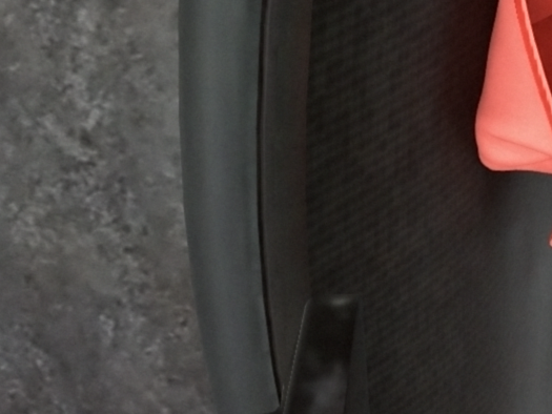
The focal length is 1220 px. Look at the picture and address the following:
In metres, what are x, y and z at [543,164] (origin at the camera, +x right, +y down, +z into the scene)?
(0.067, -0.011, 0.300)

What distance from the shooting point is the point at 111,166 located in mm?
1415

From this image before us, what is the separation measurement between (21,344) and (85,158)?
303 millimetres

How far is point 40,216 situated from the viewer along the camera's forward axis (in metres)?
1.468

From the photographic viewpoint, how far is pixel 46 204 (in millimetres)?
1457

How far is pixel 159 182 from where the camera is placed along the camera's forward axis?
4.655 ft

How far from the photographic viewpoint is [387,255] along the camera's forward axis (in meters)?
0.286

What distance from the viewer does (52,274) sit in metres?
1.516

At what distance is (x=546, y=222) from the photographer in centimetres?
39.8

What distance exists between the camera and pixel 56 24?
1321 millimetres

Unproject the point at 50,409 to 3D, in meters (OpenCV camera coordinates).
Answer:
(-0.290, 0.263, 1.644)

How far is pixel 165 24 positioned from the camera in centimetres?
130.3

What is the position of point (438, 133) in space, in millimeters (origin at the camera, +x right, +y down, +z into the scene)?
(39, -17, 287)
